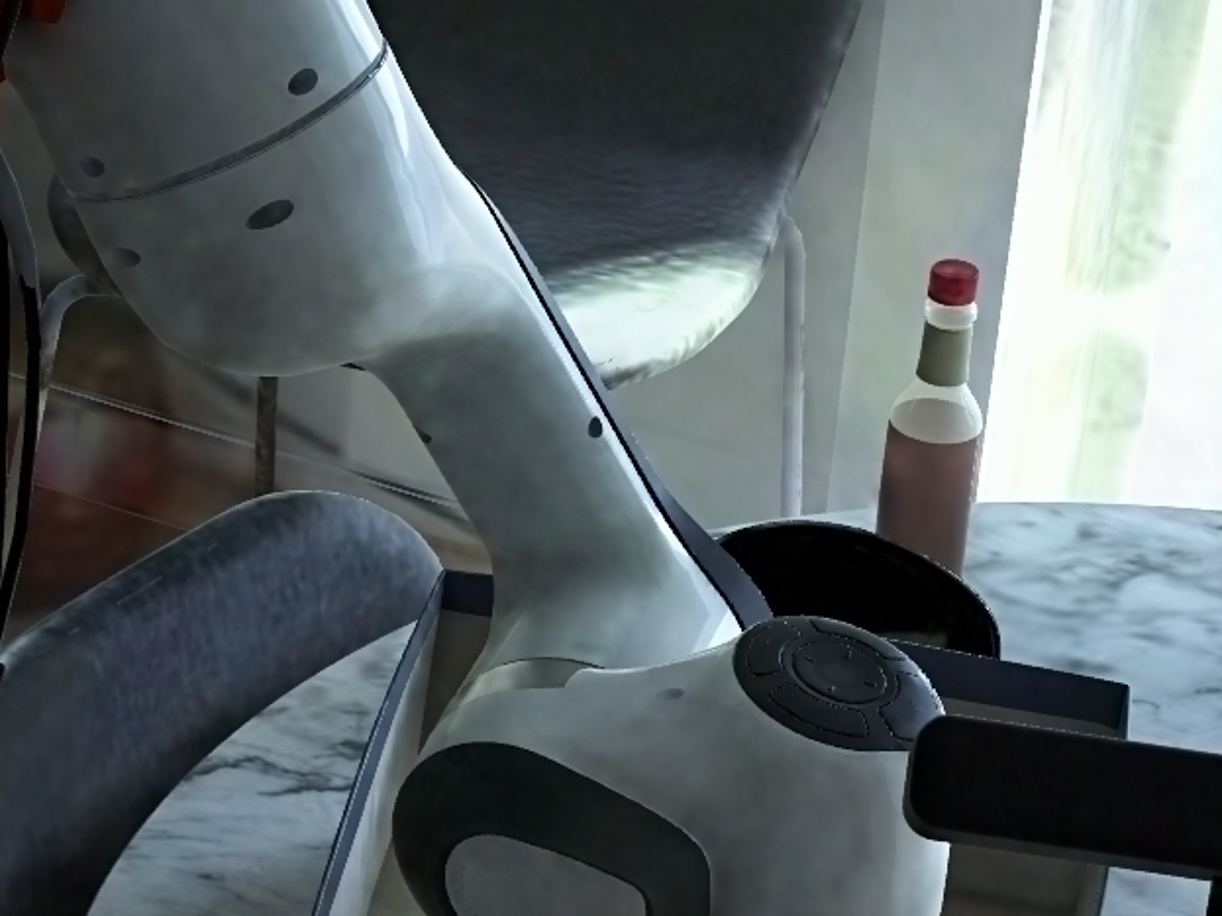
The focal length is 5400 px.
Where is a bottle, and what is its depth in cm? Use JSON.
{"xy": [913, 491], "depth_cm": 257.7}
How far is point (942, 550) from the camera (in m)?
2.594
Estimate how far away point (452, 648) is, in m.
2.348
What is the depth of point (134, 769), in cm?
245.9
